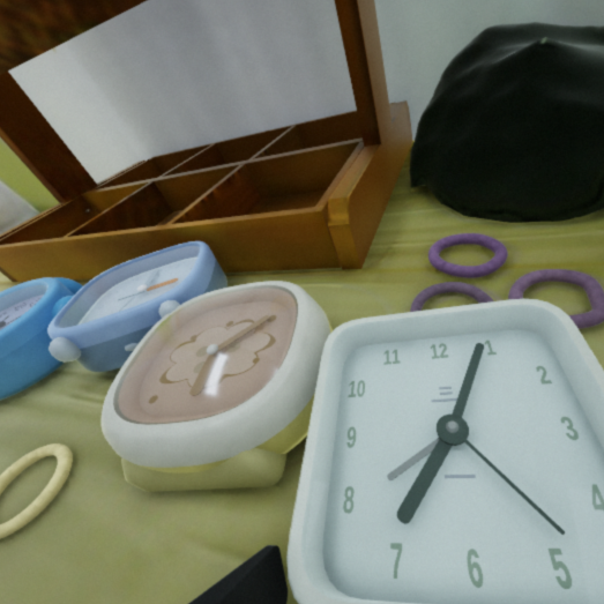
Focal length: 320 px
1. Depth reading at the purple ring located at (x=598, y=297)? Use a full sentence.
Along the camera's viewing axis, the purple ring located at (x=598, y=297) is 4.7 inches out.
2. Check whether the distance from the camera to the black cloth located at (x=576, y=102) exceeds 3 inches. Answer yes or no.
yes
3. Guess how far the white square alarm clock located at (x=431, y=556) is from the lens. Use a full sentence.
Judging by eye, the white square alarm clock located at (x=431, y=556) is 2.4 inches from the camera.
